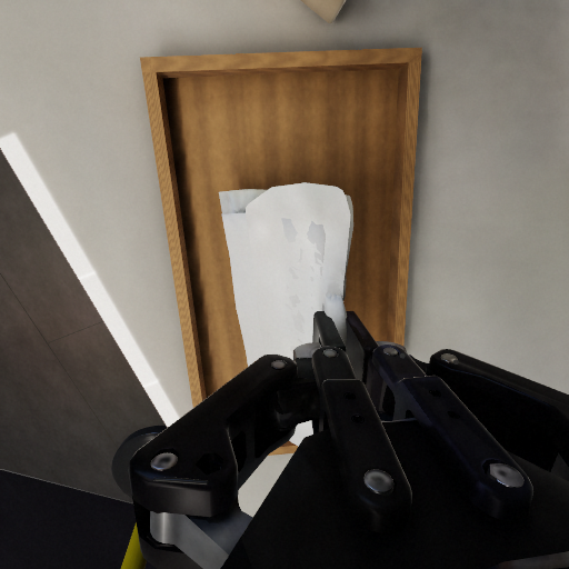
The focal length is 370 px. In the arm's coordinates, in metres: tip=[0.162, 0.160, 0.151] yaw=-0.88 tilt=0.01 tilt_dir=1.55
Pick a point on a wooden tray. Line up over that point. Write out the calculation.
Wooden tray: at (182, 290)
Where the gripper would land: (301, 264)
Gap right in the picture: about -0.087 m
Gap up in the picture: about -0.015 m
Picture right, in the arm's axes = (cos(yaw), sin(yaw)) = (cos(-0.88), sin(-0.88)) = (0.637, -0.771)
Picture up, in the arm's axes = (-sin(yaw), cos(yaw)) = (0.771, 0.637)
Move = gap right * picture right + gap up * picture up = -0.087 * (0.637, -0.771) + (-0.015) * (0.771, 0.637) = (-0.067, 0.058) m
Target = tip + move = (0.162, 0.160) + (-0.067, 0.058) = (0.095, 0.218) m
Distance to move = sqrt((-0.067)^2 + 0.058^2) = 0.089 m
Already lined up (within 0.02 m)? 0.089 >= 0.02, so no
